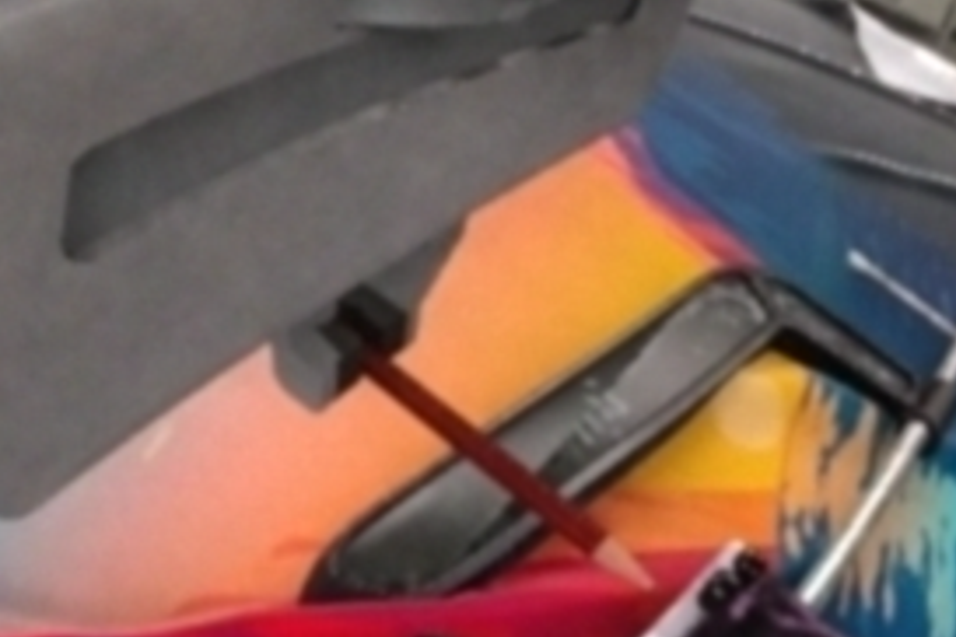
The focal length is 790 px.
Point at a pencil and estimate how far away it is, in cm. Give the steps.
Position in the image: (558, 505)
Opposite edges: (364, 357), (664, 597)
Size in pixels = √((664 - 364)² + (597 - 357)²) = 384 px
True size ≈ 9.0 cm
Distance = focal length · true size / size in pixels = 790 · 9.0 / 384 = 18.5 cm
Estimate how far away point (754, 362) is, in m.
0.338
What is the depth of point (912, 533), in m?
0.301
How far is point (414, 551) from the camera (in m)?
0.240
